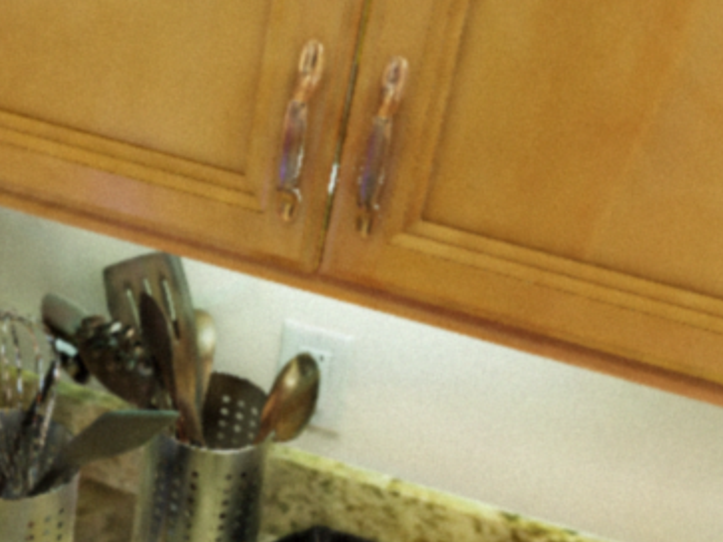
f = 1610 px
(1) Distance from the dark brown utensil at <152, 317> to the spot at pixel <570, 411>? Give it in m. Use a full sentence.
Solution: Measured in 3D, the distance from the spot at pixel <570, 411> to the dark brown utensil at <152, 317> is 0.39 meters.
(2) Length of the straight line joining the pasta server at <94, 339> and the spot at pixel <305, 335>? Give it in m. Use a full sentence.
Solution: A string stretched from the pasta server at <94, 339> to the spot at pixel <305, 335> would measure 0.21 meters.
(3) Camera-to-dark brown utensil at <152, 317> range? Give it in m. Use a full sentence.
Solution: In camera coordinates, the dark brown utensil at <152, 317> has a depth of 1.39 meters.
